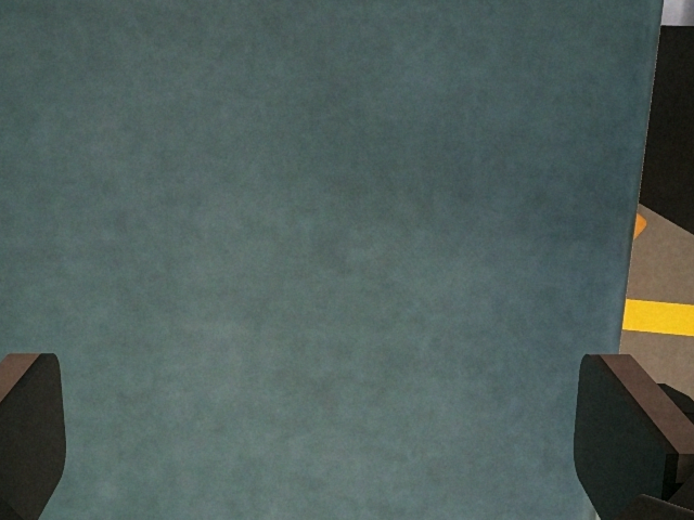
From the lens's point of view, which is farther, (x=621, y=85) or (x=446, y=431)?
(x=446, y=431)

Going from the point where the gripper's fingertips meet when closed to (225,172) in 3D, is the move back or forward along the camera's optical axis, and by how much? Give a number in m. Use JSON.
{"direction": "forward", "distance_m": 0.289}

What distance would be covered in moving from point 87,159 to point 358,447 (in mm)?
207

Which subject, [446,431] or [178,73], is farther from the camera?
[446,431]

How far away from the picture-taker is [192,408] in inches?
18.74

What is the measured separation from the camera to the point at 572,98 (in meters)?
0.439

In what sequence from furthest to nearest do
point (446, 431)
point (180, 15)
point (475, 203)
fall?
point (446, 431) → point (475, 203) → point (180, 15)

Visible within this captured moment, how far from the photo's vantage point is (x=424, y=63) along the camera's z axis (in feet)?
1.419

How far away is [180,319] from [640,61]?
262mm

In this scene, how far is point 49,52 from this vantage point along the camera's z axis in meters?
0.426

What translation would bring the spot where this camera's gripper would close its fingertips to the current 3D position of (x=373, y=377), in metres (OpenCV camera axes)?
(0.019, 0.039, 0.319)

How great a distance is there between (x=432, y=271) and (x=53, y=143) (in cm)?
19.9

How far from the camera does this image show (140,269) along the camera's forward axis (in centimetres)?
45.5

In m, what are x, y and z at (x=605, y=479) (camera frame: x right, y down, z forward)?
(0.039, 0.033, 0.135)

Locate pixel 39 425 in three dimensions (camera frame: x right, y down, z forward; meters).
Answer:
(-0.047, 0.025, 0.136)

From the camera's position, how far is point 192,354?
1.536 feet

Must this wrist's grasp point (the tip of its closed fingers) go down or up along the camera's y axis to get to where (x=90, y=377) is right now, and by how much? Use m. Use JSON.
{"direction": "down", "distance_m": 0.039}

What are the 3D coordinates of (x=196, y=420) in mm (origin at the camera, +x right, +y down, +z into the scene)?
(-80, 86, 478)

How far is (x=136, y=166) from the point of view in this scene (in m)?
0.442

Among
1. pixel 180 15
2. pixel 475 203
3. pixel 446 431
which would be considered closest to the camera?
pixel 180 15

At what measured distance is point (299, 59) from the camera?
0.430m

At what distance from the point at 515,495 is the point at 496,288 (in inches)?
4.72

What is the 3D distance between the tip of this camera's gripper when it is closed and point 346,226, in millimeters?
300

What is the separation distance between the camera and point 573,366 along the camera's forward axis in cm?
47.5

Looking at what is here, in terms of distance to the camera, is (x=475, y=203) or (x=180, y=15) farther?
(x=475, y=203)

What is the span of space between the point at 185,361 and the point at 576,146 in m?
0.227

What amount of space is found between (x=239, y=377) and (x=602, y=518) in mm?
350
